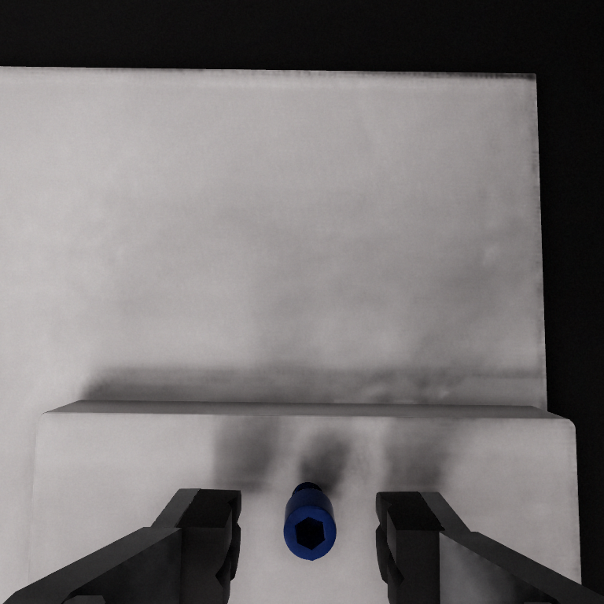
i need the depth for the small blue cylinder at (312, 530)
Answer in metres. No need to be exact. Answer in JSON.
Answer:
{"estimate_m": 0.08}
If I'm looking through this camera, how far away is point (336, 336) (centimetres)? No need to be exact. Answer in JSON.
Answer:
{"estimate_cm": 10}
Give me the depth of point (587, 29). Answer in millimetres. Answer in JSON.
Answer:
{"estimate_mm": 117}
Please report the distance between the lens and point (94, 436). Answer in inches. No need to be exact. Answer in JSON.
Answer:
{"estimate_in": 3}
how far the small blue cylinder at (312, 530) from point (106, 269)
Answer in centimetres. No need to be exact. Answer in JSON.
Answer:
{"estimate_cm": 10}
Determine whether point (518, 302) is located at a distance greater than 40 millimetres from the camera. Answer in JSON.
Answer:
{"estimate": true}
